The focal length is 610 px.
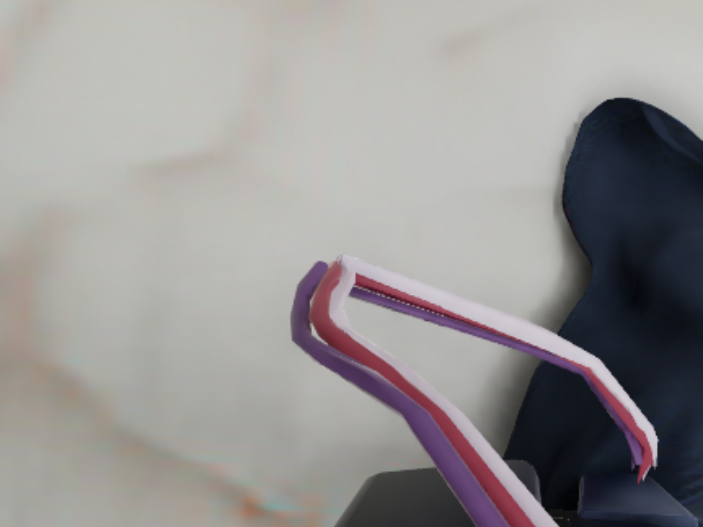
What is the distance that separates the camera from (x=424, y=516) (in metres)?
0.07

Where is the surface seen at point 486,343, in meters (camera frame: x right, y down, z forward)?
(0.039, 0.022, 0.163)

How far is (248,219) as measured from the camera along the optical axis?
175 mm

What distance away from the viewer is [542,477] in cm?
13.6

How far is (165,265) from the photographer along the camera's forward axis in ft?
0.59

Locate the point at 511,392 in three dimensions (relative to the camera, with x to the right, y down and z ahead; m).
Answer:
(0.046, 0.036, 0.162)

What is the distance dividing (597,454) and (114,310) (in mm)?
130

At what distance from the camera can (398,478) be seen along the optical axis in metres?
0.08

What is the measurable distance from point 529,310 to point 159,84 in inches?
4.41

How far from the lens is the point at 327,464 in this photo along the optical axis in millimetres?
173

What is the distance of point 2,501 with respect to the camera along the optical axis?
19.1 cm

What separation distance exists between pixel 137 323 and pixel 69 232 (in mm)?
29

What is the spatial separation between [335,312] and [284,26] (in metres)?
0.13

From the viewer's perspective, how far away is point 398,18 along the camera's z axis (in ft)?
0.54

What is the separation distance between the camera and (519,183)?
160 mm

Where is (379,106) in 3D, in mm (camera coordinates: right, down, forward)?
(10, -41, 167)
